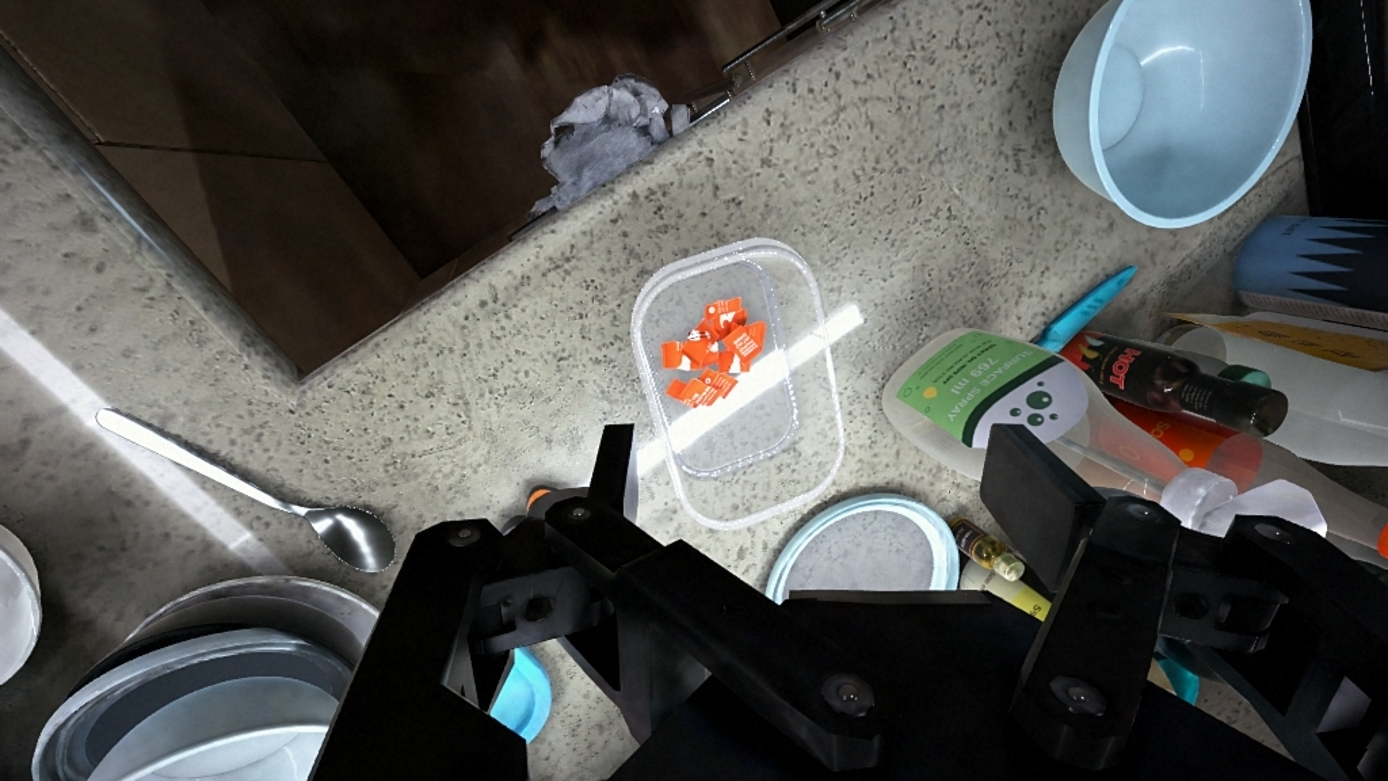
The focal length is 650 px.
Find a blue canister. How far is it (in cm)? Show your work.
Pixel: (1333, 265)
Endpoints: (1309, 317), (1315, 217)
Apparent size = √((1315 - 1309)² + (317 - 217)²) = 100 px
Real size ≈ 8.6 cm
Distance from the camera = focal length · real size / apparent size = 650 · 8.6 / 100 = 55.9 cm
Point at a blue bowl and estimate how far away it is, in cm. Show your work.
Pixel: (1184, 122)
Endpoints: (1053, 113), (1295, 113)
Apparent size = 1295 - 1053 = 242 px
Real size ≈ 17.3 cm
Distance from the camera = focal length · real size / apparent size = 650 · 17.3 / 242 = 46.5 cm
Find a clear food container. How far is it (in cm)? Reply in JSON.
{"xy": [743, 458], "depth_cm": 51.3}
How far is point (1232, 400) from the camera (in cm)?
44.1
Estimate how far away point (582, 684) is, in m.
0.540
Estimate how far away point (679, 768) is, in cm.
7.4
